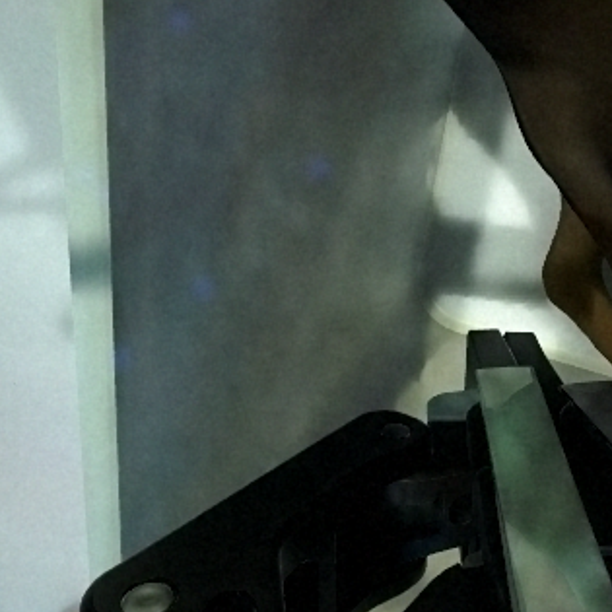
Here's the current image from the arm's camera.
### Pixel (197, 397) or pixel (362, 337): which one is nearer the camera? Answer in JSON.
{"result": "pixel (197, 397)"}

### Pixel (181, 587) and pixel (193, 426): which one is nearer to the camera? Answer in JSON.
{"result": "pixel (181, 587)"}

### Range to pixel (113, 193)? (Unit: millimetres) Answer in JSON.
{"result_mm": 104}

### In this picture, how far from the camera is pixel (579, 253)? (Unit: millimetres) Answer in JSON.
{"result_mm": 221}

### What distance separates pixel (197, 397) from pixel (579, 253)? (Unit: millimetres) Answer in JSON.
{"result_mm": 132}

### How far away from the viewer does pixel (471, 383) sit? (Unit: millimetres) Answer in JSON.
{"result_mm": 159}

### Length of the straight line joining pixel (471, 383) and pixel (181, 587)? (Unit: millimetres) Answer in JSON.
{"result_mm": 88}

